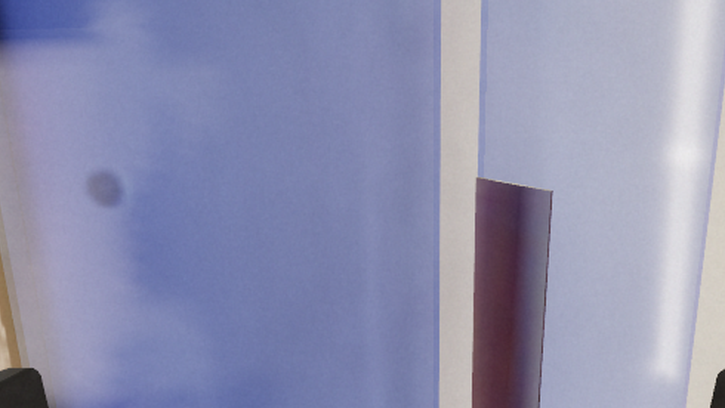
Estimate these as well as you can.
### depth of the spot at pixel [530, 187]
It's about 8 cm away.

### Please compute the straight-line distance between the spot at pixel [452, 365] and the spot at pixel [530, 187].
Looks like 12 cm.

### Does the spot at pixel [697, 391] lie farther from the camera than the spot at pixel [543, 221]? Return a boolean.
true

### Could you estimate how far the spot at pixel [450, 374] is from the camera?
I'd estimate 20 cm.

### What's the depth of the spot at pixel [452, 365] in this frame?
Depth: 20 cm.

